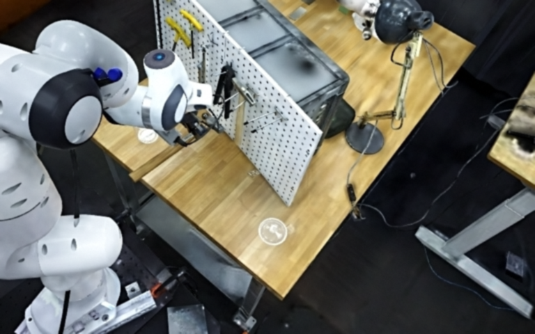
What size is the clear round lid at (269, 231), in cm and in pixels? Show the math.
Real span ≈ 9.3 cm
Edges: (258, 231), (287, 231)
Apparent span = 287 − 258 = 29 px
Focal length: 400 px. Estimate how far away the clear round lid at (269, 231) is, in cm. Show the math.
Depth = focal length × real span ÷ apparent span = 400 × 9.3 ÷ 29 = 128.3 cm
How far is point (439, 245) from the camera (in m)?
2.118
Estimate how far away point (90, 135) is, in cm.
54.8
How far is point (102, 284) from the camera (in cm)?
93.0
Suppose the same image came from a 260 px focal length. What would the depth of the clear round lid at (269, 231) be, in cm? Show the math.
Depth = focal length × real span ÷ apparent span = 260 × 9.3 ÷ 29 = 83.4 cm
